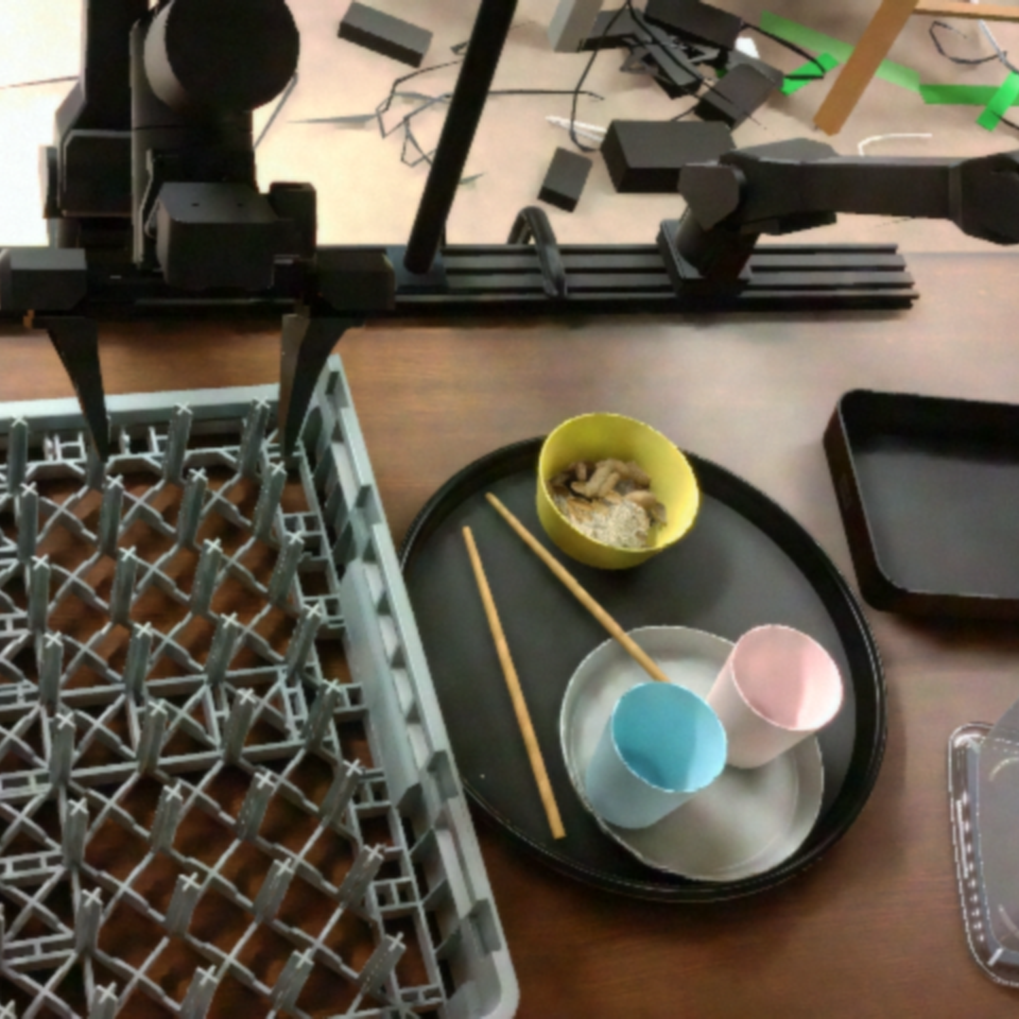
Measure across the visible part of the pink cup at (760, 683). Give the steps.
Real size ≈ 7.3 cm
Edges: (735, 645), (798, 740)
Apparent size = √((798 − 735)² + (740 − 645)²) = 114 px
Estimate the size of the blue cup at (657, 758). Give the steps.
Real size ≈ 10.0 cm
Edges: (623, 827), (691, 691)
Apparent size = √((691 − 623)² + (827 − 691)²) = 152 px
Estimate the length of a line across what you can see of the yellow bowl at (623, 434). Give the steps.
Real size ≈ 12.2 cm
Edges: (537, 491), (698, 491)
Apparent size = 698 − 537 = 161 px
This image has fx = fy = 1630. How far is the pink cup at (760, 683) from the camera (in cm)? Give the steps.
Depth = focal length × real size ÷ apparent size = 1630 × 7.3 ÷ 114 = 104.4 cm
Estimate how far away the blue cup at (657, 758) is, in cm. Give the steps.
Depth = focal length × real size ÷ apparent size = 1630 × 10.0 ÷ 152 = 107.2 cm
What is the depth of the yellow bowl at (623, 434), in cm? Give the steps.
Depth = focal length × real size ÷ apparent size = 1630 × 12.2 ÷ 161 = 123.5 cm
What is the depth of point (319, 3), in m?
2.589
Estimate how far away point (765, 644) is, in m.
1.089
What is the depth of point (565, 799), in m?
1.070
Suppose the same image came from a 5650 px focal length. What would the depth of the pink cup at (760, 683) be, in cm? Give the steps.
Depth = focal length × real size ÷ apparent size = 5650 × 7.3 ÷ 114 = 361.8 cm
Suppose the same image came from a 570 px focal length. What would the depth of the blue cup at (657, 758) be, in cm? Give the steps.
Depth = focal length × real size ÷ apparent size = 570 × 10.0 ÷ 152 = 37.5 cm
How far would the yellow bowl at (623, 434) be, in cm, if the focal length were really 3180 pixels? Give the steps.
Depth = focal length × real size ÷ apparent size = 3180 × 12.2 ÷ 161 = 241.0 cm
